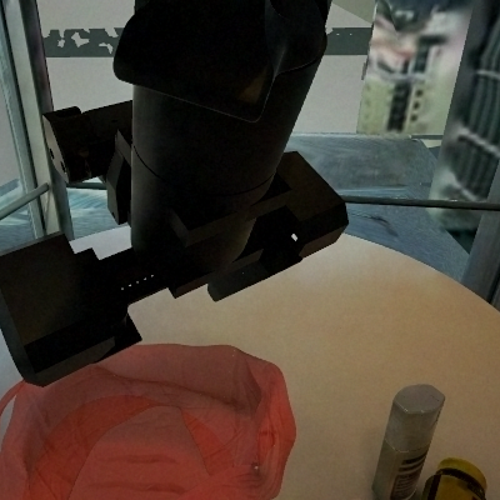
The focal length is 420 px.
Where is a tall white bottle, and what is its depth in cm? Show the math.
Pixel: (399, 474)
Edges: (377, 463), (419, 474)
Size in pixels = √((419 − 377)² + (474 − 463)²) = 43 px
Real size ≈ 3.8 cm
Distance = focal length × real size ÷ size in pixels = 420 × 3.8 ÷ 43 = 37.1 cm
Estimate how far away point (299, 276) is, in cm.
77.3
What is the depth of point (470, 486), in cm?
35.6
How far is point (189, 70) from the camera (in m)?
0.090
